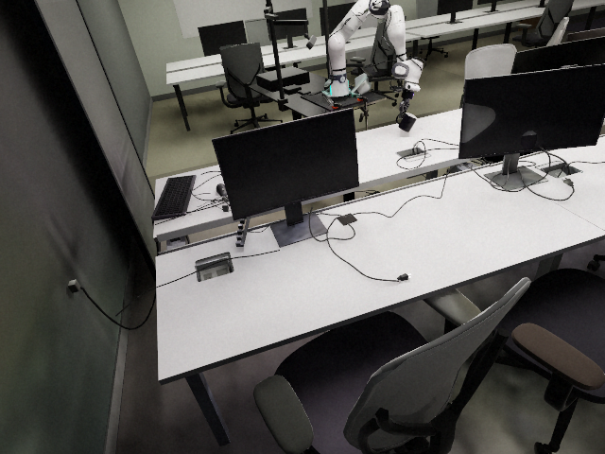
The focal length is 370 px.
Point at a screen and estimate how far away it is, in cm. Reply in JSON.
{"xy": [270, 168], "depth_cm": 147.9}
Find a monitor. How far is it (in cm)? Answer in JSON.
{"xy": [542, 108], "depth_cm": 160.6}
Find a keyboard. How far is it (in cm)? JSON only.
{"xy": [181, 195], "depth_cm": 206.1}
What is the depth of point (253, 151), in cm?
142.8
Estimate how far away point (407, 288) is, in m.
1.321
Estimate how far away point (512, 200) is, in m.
1.694
